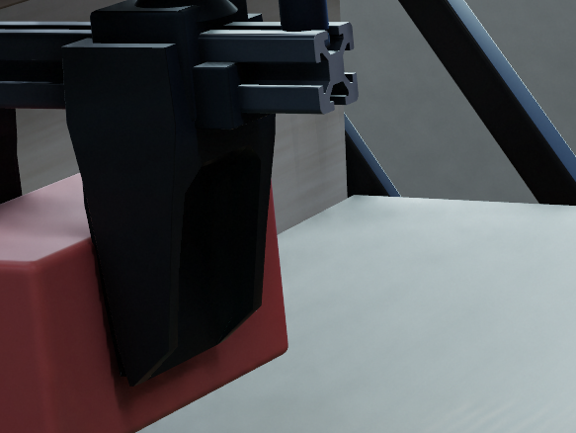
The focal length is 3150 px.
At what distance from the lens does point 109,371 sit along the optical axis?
0.43 metres

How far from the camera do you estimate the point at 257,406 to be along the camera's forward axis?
837 mm

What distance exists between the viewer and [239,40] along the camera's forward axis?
0.42 meters

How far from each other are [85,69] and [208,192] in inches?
1.16

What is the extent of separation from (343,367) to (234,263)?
1.414 feet

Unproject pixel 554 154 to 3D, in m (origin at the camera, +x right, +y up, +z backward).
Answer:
(0.091, 0.021, -1.070)

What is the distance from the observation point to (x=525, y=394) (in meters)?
0.84

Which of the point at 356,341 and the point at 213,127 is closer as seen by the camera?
the point at 213,127

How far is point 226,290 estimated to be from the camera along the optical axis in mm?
446

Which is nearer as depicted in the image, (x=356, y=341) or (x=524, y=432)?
(x=524, y=432)

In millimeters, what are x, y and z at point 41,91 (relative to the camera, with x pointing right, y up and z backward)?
(-34, 17, -435)

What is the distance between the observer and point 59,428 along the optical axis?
42.4 centimetres

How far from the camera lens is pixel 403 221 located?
1.05 meters

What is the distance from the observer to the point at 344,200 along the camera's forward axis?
43.02 inches

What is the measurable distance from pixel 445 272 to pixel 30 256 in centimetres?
56.4

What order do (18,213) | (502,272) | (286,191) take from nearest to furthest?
(18,213)
(502,272)
(286,191)

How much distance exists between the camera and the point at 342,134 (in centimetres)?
109.1

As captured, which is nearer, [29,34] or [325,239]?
[29,34]

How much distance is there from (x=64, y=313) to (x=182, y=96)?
3.4 centimetres

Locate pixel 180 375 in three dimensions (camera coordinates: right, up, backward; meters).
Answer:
(-0.015, -0.023, -0.448)

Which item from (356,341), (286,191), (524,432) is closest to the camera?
(524,432)

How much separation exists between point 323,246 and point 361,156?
0.275 feet

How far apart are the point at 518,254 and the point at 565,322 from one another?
91 millimetres
